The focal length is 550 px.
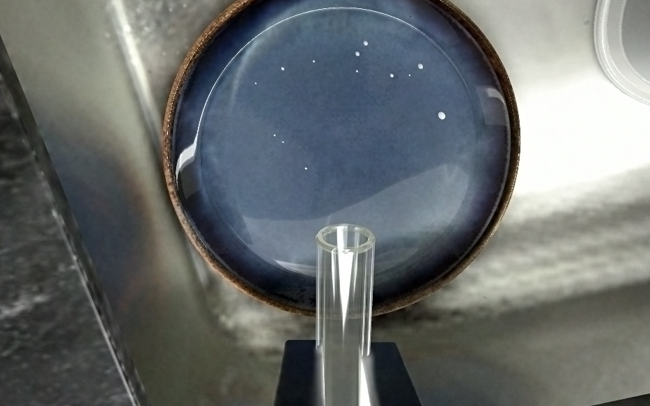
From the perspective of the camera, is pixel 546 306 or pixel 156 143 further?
pixel 546 306

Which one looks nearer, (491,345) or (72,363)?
(72,363)

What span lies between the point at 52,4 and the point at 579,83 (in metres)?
0.318

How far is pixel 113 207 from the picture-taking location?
11.27 inches

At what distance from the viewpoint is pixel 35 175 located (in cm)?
22.4

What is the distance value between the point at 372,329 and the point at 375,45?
196 millimetres

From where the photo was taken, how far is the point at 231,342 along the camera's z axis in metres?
0.390

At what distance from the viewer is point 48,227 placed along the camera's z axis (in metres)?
0.231

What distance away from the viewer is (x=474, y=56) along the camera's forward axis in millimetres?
335

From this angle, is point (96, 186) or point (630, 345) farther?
point (630, 345)

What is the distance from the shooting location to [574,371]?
31.7 centimetres

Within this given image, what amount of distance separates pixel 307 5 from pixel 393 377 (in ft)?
0.929

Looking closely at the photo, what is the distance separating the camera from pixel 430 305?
1.305ft

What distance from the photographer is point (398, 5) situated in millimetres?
327

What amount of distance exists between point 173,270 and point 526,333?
231mm

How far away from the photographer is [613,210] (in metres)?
0.394

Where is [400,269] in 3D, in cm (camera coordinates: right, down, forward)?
(5.2, 4.6, 38.1)

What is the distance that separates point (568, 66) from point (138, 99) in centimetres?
27.8

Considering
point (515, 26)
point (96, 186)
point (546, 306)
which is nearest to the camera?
point (96, 186)

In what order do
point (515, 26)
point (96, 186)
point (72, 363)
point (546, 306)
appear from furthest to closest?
point (546, 306) → point (515, 26) → point (96, 186) → point (72, 363)

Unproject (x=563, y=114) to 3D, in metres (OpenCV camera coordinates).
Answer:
(0.161, -0.060, 0.372)

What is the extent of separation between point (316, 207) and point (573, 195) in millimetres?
183

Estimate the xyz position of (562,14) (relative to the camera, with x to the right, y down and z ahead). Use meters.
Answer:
(0.152, -0.121, 0.353)
